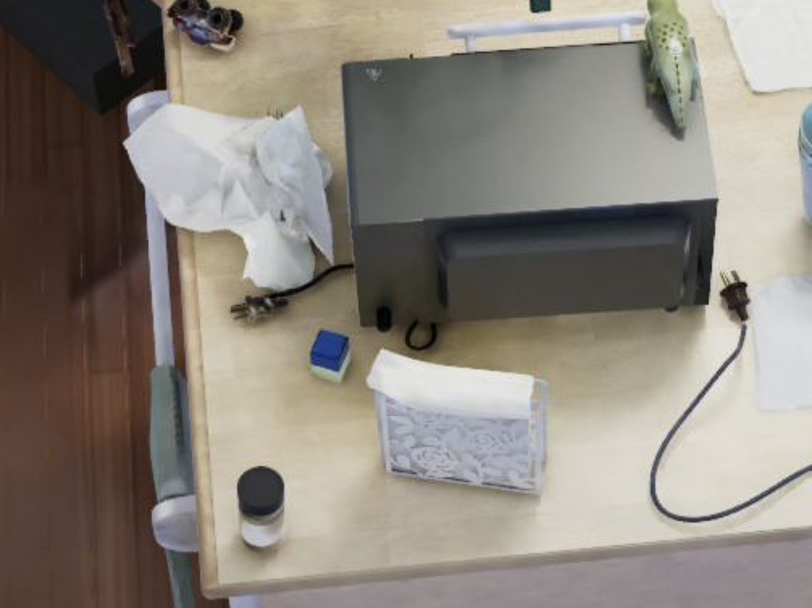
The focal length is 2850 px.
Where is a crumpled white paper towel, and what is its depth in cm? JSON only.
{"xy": [273, 158], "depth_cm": 302.4}
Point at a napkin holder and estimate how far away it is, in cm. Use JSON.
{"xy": [486, 447], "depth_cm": 277.9}
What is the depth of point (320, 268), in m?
3.021
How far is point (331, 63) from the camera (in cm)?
318.0
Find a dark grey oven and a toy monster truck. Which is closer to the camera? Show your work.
Dark grey oven: at (539, 154), depth ≈ 282.5 cm
Toy monster truck: at (197, 10), depth ≈ 319.6 cm
Comparison: 282.5 < 319.6
Closer: dark grey oven
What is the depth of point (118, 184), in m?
4.228
